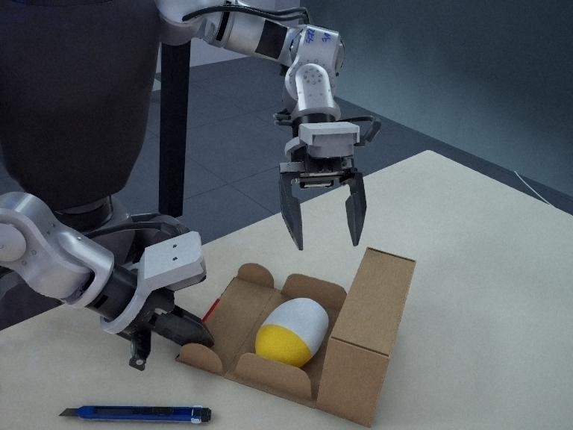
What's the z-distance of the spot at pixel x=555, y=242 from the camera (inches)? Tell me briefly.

The spot at pixel x=555, y=242 sits about 31.8 in away.

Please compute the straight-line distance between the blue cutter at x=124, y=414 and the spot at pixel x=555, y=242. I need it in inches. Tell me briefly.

approx 25.1 in

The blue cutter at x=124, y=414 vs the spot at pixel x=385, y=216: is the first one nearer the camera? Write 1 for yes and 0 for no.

1

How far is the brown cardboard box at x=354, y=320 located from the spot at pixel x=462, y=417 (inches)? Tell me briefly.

It comes to 6.0 in.

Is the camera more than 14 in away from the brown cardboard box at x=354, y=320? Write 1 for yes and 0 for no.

1

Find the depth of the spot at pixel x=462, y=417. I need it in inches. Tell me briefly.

I'd estimate 21.1 in.

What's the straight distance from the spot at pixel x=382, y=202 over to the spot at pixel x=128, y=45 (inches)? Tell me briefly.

17.5 in or so.

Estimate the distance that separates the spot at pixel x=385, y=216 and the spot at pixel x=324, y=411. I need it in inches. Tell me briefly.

14.9 in or so.

